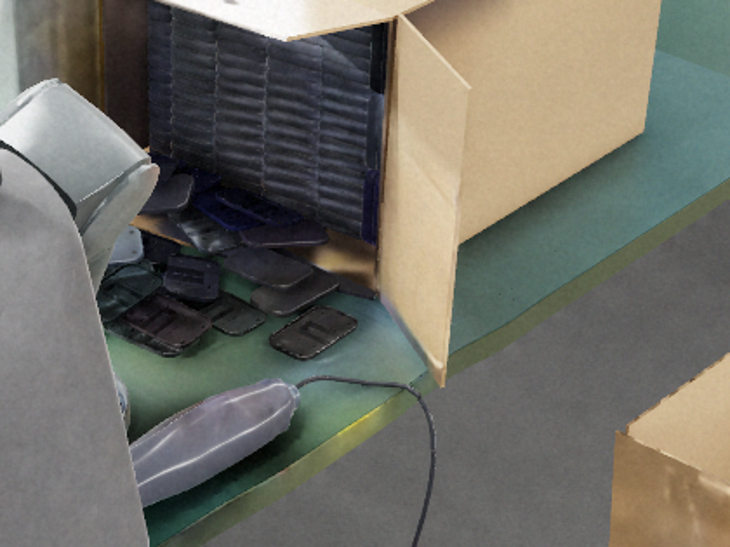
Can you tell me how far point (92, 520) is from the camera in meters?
1.004

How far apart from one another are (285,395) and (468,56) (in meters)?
0.317

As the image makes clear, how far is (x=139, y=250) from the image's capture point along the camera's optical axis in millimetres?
1578

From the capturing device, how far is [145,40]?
1699 millimetres

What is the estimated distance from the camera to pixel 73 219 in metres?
1.012

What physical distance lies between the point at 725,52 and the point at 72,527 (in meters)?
1.153

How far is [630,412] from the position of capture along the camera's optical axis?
108.32 inches

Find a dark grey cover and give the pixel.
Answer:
(275, 270)

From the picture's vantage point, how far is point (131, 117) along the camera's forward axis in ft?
5.645

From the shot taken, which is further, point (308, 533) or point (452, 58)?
point (308, 533)

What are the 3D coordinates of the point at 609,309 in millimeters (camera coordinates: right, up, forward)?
(353, -53, 2970)

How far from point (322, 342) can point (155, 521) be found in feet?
0.776

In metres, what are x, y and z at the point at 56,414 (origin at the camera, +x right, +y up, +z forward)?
(-0.145, -0.066, 0.974)

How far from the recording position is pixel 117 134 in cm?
104.6

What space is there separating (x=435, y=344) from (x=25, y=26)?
0.422 metres

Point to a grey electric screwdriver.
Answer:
(249, 428)

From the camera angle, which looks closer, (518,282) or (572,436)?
(518,282)

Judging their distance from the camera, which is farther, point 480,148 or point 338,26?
point 480,148

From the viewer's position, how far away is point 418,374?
1.485 metres
